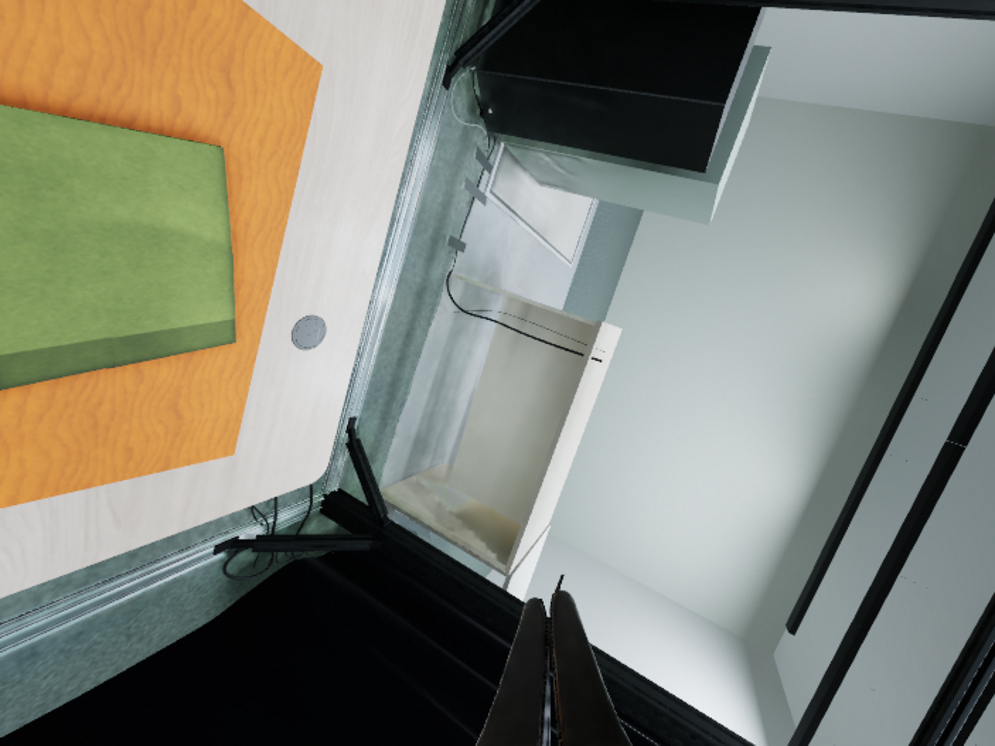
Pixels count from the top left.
fingers to pixel [21, 357] forward along the tool axis (cm): 14.9
pixel [113, 171] forward distance from tips along the tool axis (cm): 18.7
pixel [190, 261] camera range (cm): 27.4
pixel [113, 171] sideways correction (cm; use signs: + is left): 25.5
